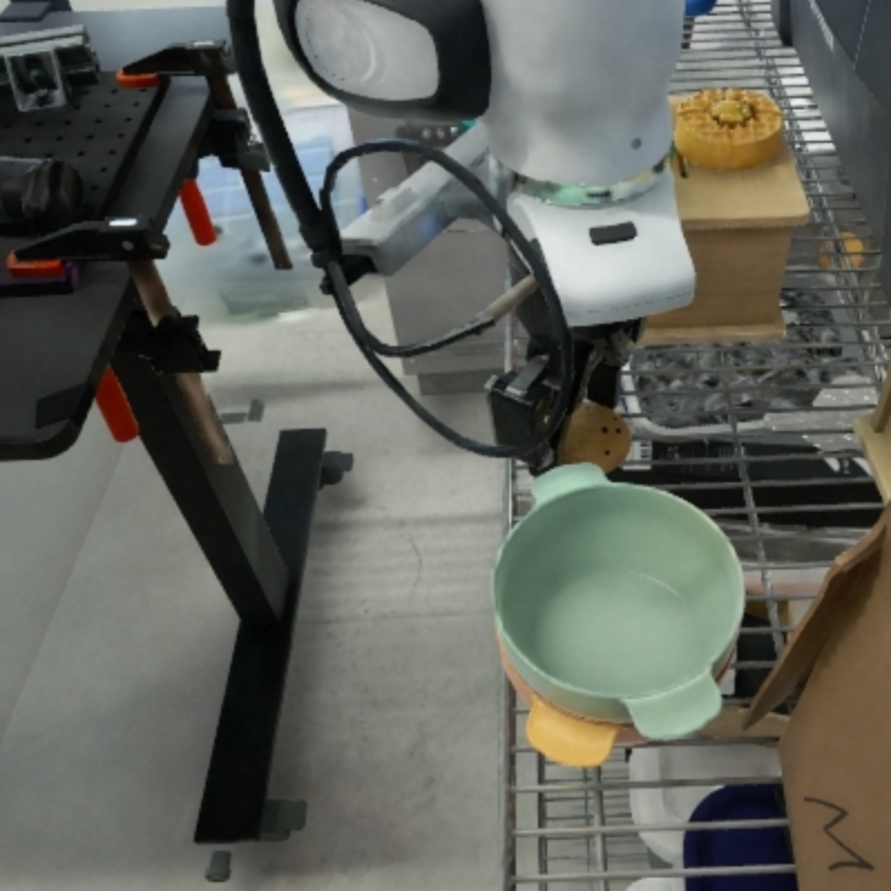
Q1. The sage green bowl near (619, 624): how wide in cm?
A1. approximately 12.0 centimetres

Q2. If I'm looking through this camera, how far away is the sage green bowl near (619, 624) in cm?
A2. approximately 47.0 centimetres

